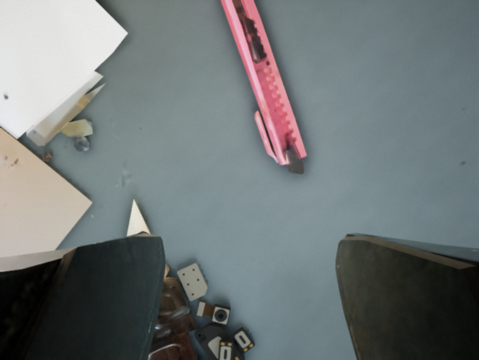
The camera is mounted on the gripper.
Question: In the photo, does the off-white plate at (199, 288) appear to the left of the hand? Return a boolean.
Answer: true

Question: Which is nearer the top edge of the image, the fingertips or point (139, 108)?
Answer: point (139, 108)

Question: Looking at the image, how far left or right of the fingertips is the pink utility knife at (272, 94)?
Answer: right: 0.6 inches

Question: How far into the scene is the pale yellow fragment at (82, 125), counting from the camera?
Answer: about 8.9 inches

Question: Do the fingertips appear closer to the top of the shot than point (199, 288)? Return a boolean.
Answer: true

